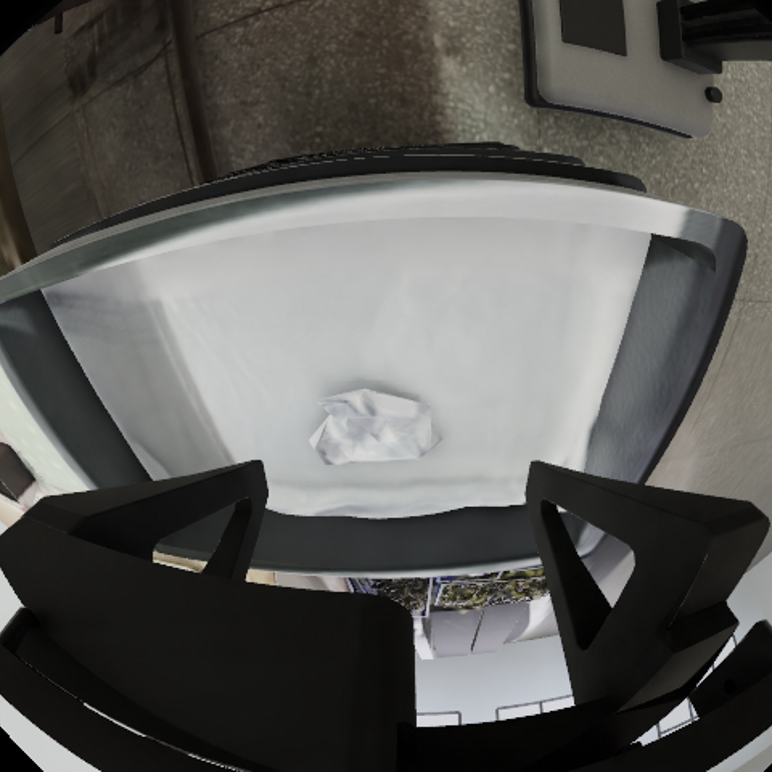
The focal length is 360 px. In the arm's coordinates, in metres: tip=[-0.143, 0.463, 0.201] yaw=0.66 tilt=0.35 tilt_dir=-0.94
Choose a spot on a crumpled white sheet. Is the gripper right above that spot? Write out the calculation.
Crumpled white sheet: pixel (373, 438)
Spot straight below the gripper: (401, 299)
Error right in the image ≈ -0.022 m
Error up in the image ≈ -0.113 m
Image right, in the arm's axes = (cos(yaw), sin(yaw)) = (cos(0.66), sin(0.66)) = (0.790, 0.613)
Image up, in the arm's axes = (-sin(yaw), cos(yaw)) = (-0.613, 0.790)
Move = error right × image right + error up × image up = -0.022 × (0.790, 0.613) + (-0.113) × (-0.613, 0.790) = (0.052, -0.103) m
Target = tip + move = (-0.143, 0.463) + (0.052, -0.103) = (-0.091, 0.360) m
Distance to move = √(0.052² + (-0.103)²) = 0.115 m
Lined up (within 0.02 m)? 0.115 ≥ 0.02, so no
